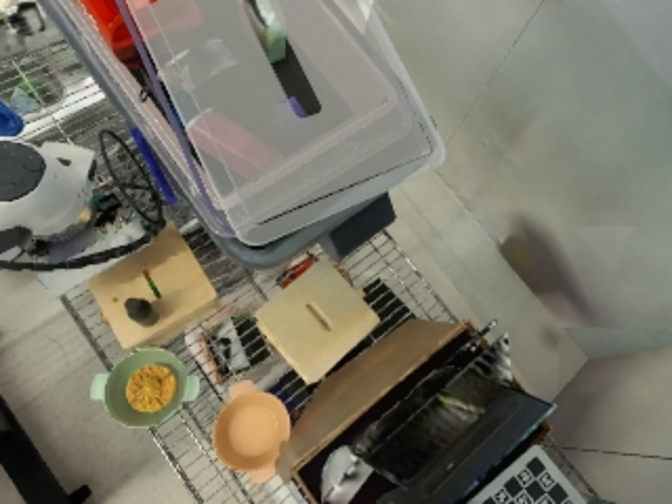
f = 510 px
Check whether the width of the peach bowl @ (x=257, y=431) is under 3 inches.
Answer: No.
